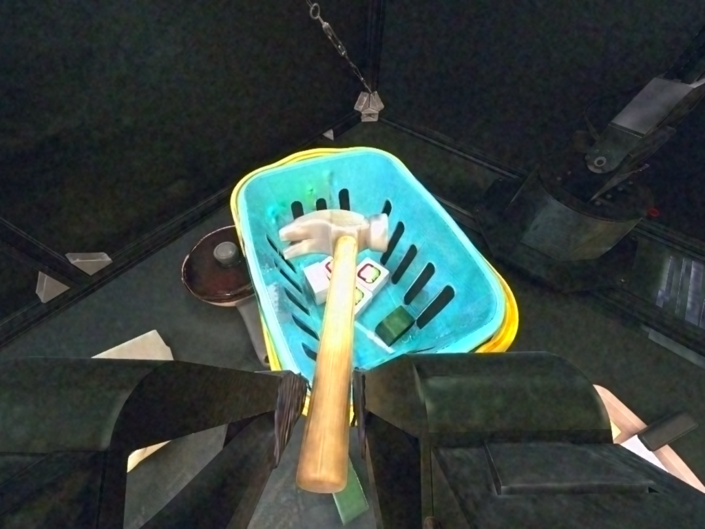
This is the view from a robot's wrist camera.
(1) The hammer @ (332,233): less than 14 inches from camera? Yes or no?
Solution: Yes
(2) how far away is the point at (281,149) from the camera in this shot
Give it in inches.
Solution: Around 19.2 inches
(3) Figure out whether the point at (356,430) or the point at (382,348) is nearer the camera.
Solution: The point at (356,430)
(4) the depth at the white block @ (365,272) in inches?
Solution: Around 13.1 inches
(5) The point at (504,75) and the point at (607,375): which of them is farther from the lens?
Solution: The point at (504,75)
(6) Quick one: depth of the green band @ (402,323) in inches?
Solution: Around 11.4 inches
